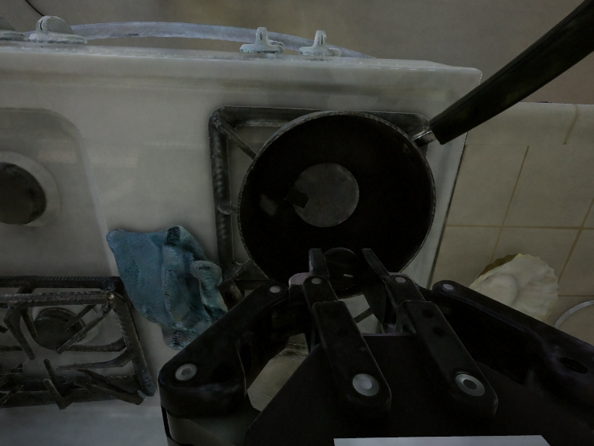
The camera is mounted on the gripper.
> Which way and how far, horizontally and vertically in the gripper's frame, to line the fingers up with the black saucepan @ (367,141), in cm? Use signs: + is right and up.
[6.0, 6.6]
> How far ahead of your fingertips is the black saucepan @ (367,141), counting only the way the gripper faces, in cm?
17.0
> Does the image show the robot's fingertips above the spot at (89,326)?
yes
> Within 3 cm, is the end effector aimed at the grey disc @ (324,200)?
yes
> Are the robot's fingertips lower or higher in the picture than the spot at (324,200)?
lower
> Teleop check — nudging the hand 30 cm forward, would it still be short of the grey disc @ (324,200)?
no
